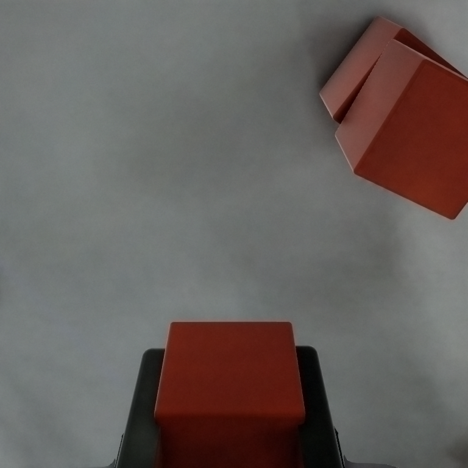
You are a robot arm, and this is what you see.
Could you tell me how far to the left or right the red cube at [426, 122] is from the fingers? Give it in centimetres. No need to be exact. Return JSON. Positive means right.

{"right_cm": 4}

